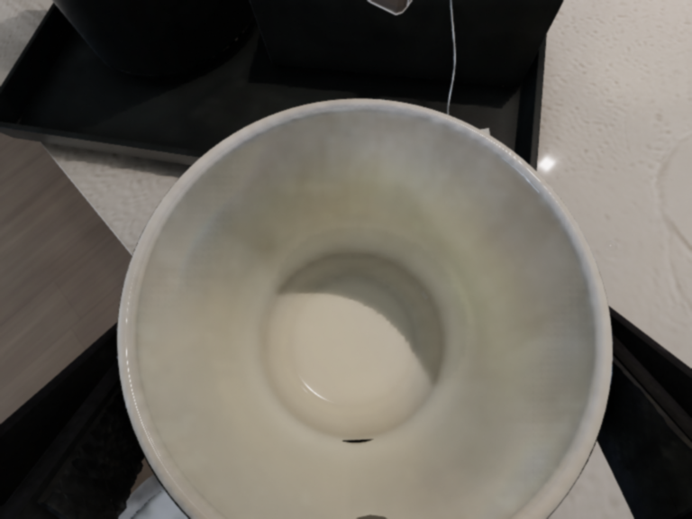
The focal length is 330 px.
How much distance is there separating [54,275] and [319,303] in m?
1.425

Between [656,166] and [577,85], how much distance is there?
0.068 metres

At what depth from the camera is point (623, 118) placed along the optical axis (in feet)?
0.653

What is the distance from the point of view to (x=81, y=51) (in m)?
0.253

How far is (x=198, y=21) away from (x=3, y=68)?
0.188 meters

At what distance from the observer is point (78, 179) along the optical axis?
0.732ft

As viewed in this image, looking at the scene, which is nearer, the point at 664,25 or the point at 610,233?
the point at 610,233

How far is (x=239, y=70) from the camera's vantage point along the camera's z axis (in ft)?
0.763

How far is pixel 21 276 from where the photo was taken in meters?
1.168

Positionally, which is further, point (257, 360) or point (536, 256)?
point (257, 360)

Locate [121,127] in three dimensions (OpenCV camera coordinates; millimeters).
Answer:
(-154, -90, 227)

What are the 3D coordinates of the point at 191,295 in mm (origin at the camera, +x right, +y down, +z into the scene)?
(-37, 9, 81)

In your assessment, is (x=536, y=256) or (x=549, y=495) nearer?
(x=549, y=495)

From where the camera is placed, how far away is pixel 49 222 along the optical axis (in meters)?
1.225

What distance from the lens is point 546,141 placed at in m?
0.199

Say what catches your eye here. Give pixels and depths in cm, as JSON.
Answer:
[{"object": "cup", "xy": [367, 270], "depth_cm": 14.7}]

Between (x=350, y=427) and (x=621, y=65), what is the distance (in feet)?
0.878

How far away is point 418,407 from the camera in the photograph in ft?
0.404
